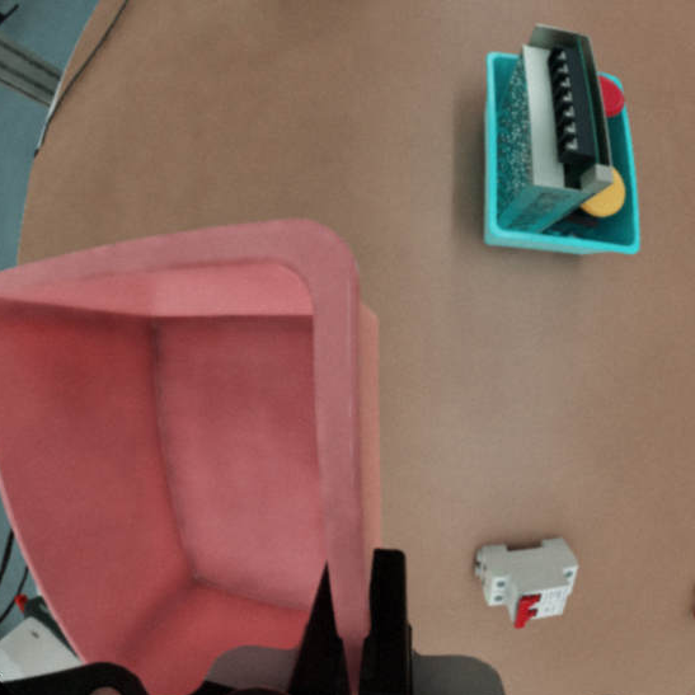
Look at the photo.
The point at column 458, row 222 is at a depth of 276 millimeters.
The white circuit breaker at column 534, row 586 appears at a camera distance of 224 millimeters.
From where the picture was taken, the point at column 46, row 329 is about 86 millimeters away.
